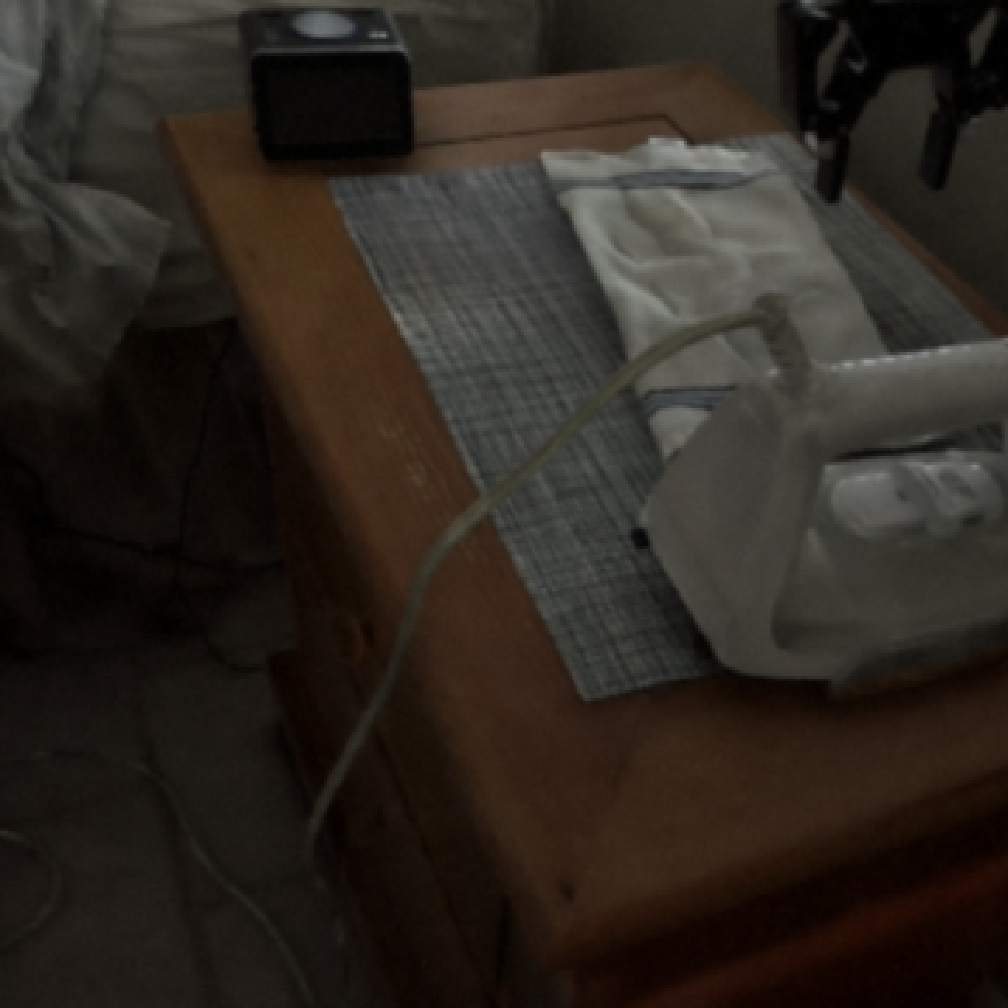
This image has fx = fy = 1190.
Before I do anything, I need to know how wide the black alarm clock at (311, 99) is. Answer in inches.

4.0 inches

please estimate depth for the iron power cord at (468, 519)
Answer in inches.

17.4 inches

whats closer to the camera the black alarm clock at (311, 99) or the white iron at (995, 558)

The white iron

